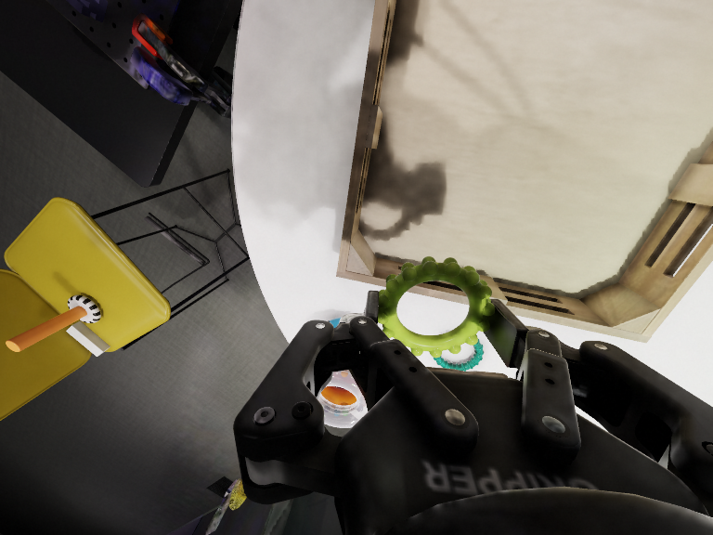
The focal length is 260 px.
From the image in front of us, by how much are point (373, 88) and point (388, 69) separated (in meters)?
0.058

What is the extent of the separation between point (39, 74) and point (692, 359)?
0.952 metres

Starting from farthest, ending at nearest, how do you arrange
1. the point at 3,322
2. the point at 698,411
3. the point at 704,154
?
the point at 3,322 > the point at 704,154 > the point at 698,411

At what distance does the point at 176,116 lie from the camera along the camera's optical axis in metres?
0.383

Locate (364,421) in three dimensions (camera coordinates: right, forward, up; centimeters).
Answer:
(0.2, 7.5, -4.4)

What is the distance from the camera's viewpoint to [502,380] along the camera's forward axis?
0.297 feet

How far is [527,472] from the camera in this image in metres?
0.062

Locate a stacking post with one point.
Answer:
(86, 306)

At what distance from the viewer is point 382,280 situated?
0.855ft

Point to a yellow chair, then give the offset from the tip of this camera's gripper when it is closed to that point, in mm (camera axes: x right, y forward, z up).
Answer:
(58, 240), offset (-930, 608, 102)

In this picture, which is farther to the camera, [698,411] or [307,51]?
[307,51]

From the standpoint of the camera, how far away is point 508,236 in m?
0.275

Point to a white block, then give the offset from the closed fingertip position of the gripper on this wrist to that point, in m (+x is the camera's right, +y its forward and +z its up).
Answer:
[84, 332], offset (-0.987, 0.737, -0.205)

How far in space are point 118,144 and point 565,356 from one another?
60.6cm

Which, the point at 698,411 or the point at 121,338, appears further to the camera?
the point at 121,338

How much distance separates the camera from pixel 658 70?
20.7cm

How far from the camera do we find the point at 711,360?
298 mm

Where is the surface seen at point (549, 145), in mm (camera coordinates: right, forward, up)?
(175, 237, 111)

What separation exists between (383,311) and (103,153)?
552 millimetres

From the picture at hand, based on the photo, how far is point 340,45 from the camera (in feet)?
0.767
